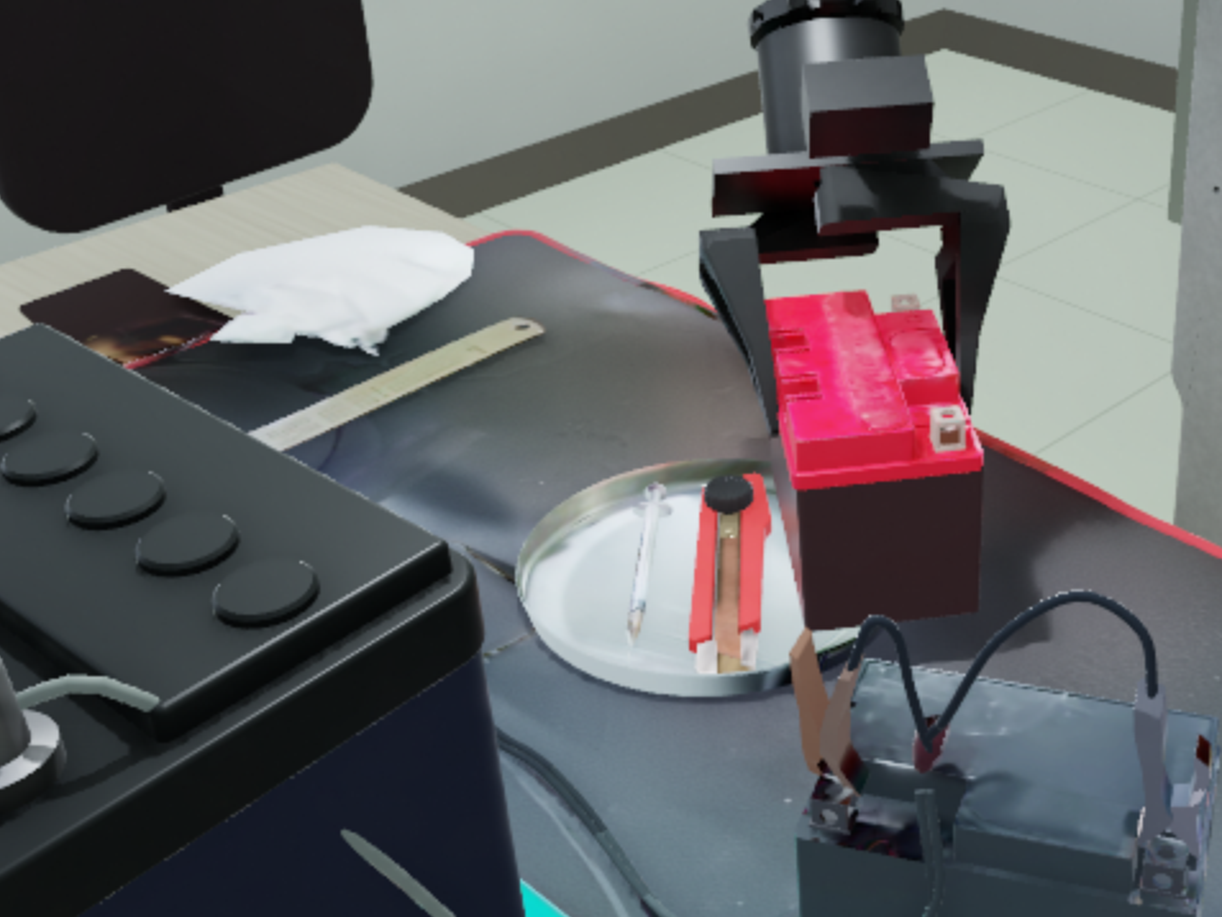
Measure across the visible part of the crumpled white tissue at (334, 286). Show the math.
True size ~ 14.5 cm
Endpoints: (195, 274), (445, 297)
Apparent size = sqrt((445 - 195)**2 + (297 - 274)**2) = 251 px
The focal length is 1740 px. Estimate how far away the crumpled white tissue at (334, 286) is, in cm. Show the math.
Distance = focal length * true size / apparent size = 1740 * 14.5 / 251 = 100.5 cm
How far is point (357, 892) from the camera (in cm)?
38.9
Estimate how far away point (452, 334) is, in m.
0.923
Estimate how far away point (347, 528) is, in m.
0.395
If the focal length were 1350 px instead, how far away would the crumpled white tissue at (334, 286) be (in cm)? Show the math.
Distance = focal length * true size / apparent size = 1350 * 14.5 / 251 = 78.0 cm
